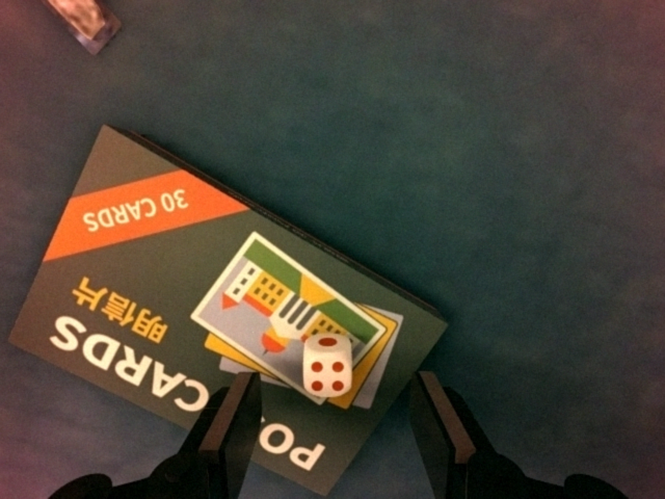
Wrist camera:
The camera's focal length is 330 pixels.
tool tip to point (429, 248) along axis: 0.033 metres.
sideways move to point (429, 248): Right: 0.040 metres.
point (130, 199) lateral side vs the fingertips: Left.
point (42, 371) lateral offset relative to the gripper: Left: 0.134 metres.
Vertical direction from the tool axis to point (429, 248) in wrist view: Up.
